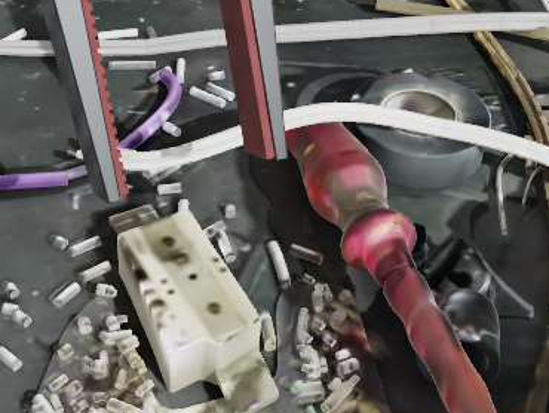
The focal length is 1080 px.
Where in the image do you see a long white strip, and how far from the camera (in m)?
(459, 23), 0.550 m

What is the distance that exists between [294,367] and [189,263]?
0.055 meters

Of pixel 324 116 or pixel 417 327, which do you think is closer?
pixel 417 327

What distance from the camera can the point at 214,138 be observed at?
44.9 centimetres

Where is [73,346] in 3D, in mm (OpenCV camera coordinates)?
(-74, 52, 399)

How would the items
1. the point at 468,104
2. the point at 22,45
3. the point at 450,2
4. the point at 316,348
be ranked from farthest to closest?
the point at 450,2, the point at 22,45, the point at 468,104, the point at 316,348

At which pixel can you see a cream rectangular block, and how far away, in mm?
(178,291), 397 mm

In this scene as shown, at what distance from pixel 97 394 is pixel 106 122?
0.321 ft

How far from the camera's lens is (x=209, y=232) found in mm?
449

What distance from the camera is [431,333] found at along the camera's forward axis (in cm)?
36.6

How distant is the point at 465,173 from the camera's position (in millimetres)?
485

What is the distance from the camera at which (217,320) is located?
1.269 ft

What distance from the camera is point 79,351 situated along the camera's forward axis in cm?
39.8

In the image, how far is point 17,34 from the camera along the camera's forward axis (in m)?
0.548

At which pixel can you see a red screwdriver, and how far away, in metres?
[370, 226], 0.405 metres

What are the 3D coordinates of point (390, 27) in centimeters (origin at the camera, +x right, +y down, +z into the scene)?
(5.9, -9.1, 54.8)

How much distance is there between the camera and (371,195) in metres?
0.423

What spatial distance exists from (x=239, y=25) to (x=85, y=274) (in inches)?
4.83

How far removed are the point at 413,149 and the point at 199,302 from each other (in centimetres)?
13.2

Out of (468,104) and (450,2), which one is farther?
(450,2)
